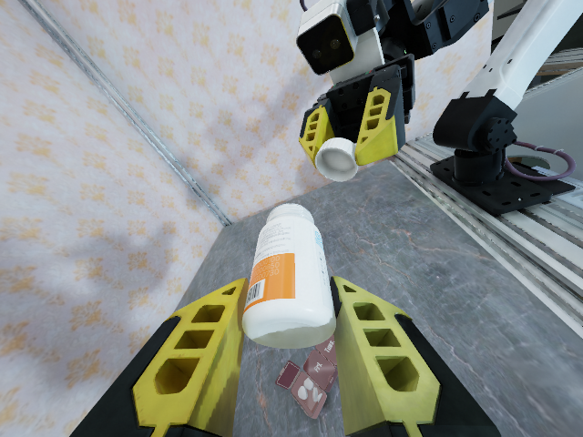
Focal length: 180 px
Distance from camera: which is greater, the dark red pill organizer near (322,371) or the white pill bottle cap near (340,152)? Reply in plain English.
Between the dark red pill organizer near (322,371) and the white pill bottle cap near (340,152), the more distant from the lens is the dark red pill organizer.

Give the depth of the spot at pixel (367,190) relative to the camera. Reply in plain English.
The estimated depth of the spot at pixel (367,190) from the camera is 51.5 centimetres.

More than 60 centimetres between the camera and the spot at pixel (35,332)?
no

